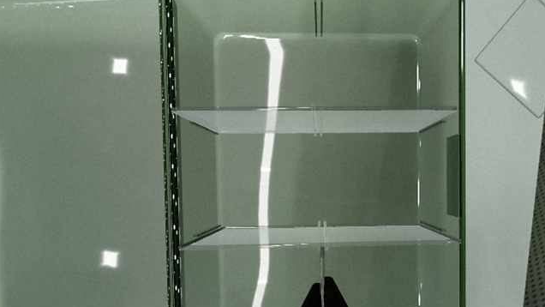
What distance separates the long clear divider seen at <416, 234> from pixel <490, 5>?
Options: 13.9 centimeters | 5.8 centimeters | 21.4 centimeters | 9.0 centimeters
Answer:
13.9 centimeters
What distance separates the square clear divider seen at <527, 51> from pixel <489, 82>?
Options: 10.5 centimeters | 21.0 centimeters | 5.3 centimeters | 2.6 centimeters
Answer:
2.6 centimeters
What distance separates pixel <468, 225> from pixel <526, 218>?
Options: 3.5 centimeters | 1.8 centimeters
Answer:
3.5 centimeters
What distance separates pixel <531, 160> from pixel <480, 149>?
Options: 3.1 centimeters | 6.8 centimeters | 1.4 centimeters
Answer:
3.1 centimeters
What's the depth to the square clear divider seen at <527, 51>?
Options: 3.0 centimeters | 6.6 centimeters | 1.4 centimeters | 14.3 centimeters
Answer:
14.3 centimeters
